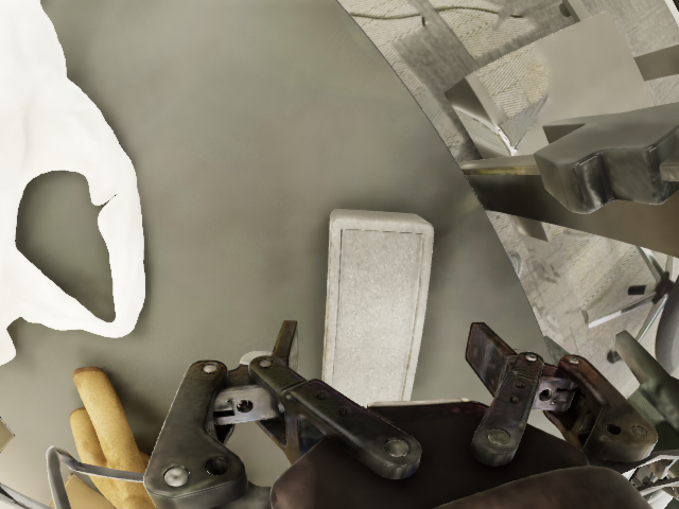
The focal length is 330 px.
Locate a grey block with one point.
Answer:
[399, 250]

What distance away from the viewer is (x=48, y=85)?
0.123 m

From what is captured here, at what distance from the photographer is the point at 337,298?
16.0 centimetres

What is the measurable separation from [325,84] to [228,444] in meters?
0.252

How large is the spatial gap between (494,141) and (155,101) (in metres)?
0.688

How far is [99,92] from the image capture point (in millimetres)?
157

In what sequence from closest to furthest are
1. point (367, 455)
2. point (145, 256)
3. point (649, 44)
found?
point (367, 455), point (145, 256), point (649, 44)

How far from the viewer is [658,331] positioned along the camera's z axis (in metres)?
1.071

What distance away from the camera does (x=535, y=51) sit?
576 millimetres

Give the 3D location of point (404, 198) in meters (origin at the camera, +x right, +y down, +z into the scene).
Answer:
(0.036, -0.031, 0.180)

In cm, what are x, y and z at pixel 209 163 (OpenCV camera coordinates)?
(-7.2, -5.1, 17.1)

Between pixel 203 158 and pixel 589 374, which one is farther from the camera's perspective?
pixel 203 158

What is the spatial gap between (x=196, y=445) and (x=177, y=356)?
0.494 ft

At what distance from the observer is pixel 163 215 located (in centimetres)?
17.6

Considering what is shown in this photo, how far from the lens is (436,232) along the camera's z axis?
184 mm

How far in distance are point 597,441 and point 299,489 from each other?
8.3cm

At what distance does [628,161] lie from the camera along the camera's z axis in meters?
0.074

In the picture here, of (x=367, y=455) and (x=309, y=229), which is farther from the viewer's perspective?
(x=309, y=229)
